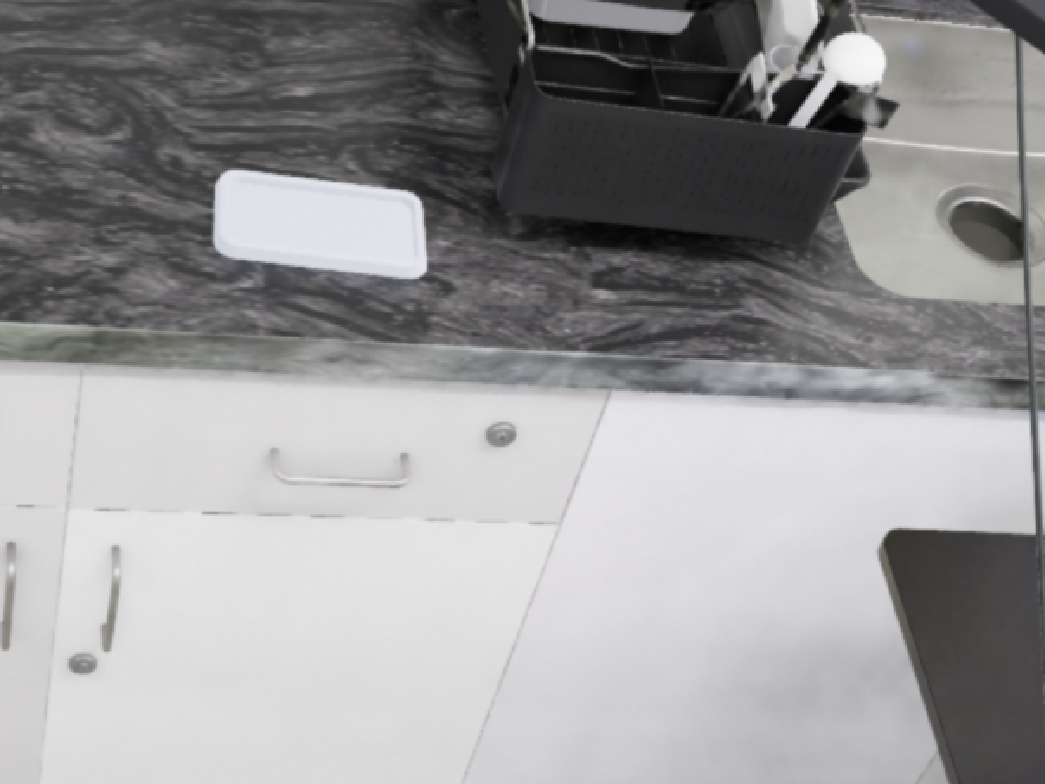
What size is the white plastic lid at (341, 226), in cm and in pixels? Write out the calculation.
Actual size: about 15.8 cm
Opposite edges: (214, 211), (423, 236)
Size in the image = sqrt((423 - 214)^2 + (236 - 211)^2) = 210 px
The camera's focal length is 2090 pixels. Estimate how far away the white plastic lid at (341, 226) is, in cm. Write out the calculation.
Distance from the camera = focal length * actual size / size in the image = 2090 * 15.8 / 210 = 157.2 cm
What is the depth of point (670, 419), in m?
1.65
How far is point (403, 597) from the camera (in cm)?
177.6
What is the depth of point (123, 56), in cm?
166.4
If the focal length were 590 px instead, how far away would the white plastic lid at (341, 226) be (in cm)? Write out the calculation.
Distance from the camera = focal length * actual size / size in the image = 590 * 15.8 / 210 = 44.4 cm
